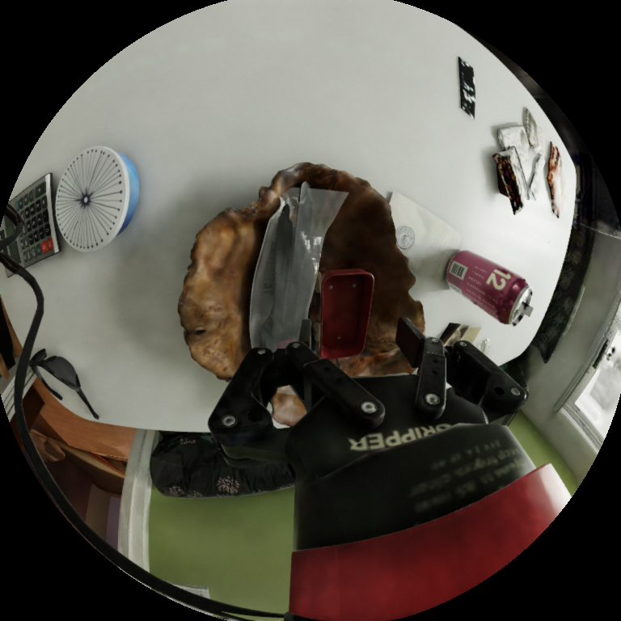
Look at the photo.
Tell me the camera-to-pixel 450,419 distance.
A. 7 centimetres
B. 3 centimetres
A
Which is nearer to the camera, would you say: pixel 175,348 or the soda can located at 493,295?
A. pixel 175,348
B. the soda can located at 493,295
B
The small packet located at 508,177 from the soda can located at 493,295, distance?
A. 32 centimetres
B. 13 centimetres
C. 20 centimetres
C
